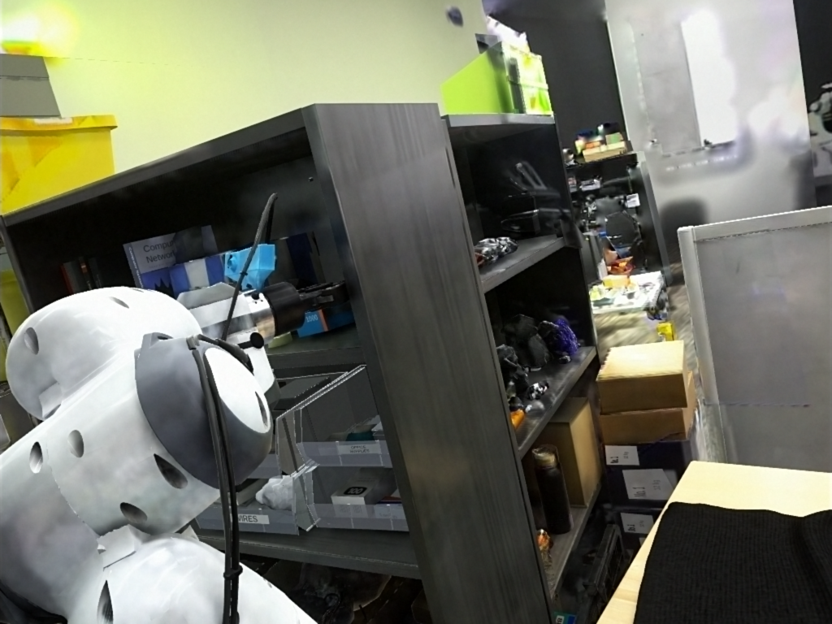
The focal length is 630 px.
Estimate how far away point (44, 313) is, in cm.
43.9
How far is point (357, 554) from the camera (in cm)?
111.8
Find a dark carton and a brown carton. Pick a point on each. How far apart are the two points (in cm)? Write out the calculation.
Dark carton: at (652, 478), depth ≈ 180.0 cm
Brown carton: at (638, 369), depth ≈ 181.0 cm
Offset in the image plane ≈ 31.6 cm
Depth offset = 181.0 − 180.0 = 1.0 cm
Distance = √(offset in the image plane² + depth offset²) = √(31.6² + 1.0²) = 31.6 cm
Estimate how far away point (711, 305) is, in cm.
215.0
